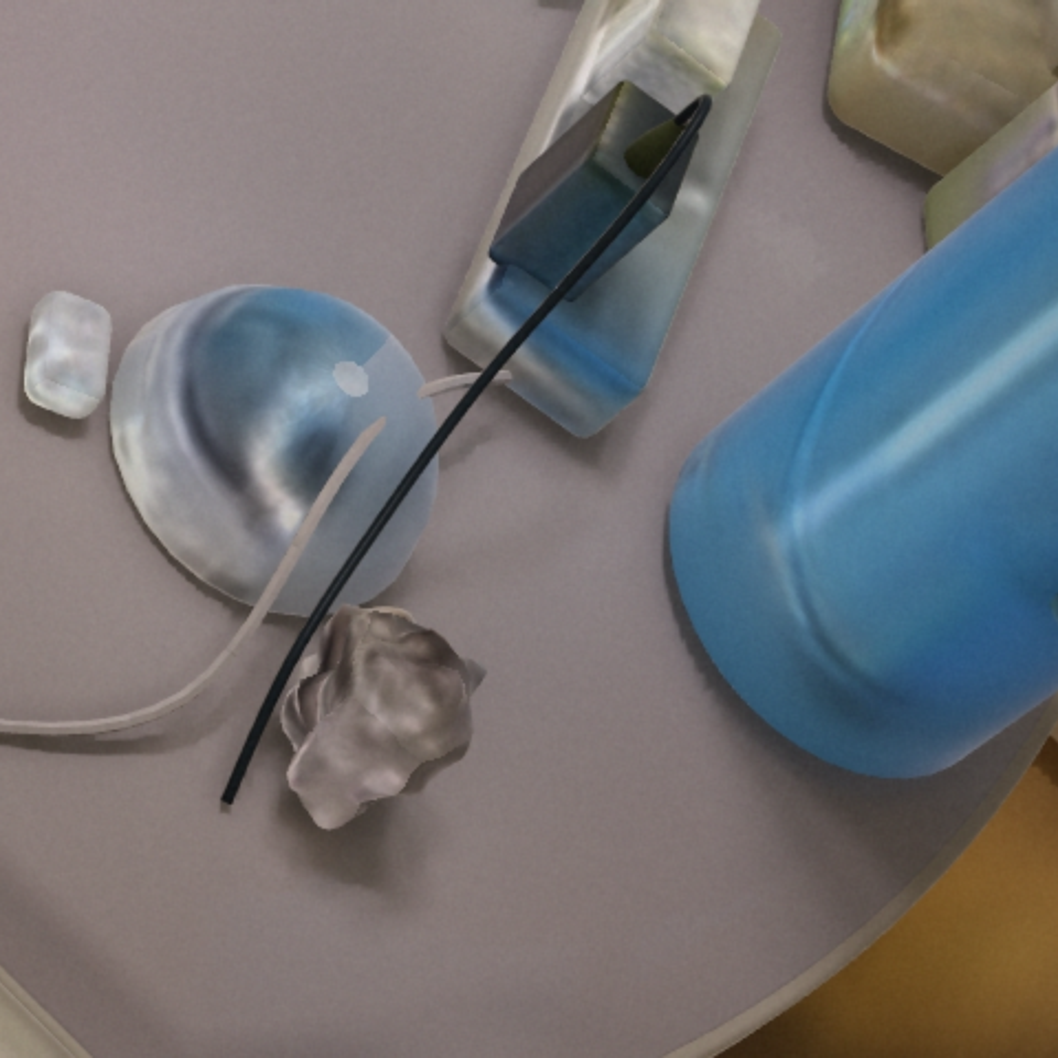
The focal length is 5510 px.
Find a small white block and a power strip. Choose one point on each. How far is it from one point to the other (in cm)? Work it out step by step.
Small white block: pixel (51, 375), depth: about 164.2 cm
Power strip: pixel (631, 173), depth: about 169.7 cm
Gap across the image: about 18.8 cm
Depth gap = 169.7 - 164.2 = 5.5 cm
Total distance = sqrt(gap across the image^2 + depth gap^2) = sqrt(18.8^2 + 5.5^2) = 19.6 cm
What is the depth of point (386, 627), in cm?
162.1
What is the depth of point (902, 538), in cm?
167.2
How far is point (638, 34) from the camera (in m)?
1.767
